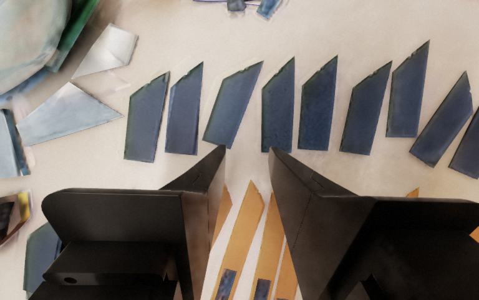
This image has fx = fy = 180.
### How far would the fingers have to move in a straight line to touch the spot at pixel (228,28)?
9.0 centimeters

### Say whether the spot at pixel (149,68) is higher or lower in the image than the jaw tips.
higher

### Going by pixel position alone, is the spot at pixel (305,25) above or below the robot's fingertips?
above

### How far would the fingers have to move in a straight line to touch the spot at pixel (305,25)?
9.9 centimeters

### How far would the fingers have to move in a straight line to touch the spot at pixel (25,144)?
16.6 centimeters

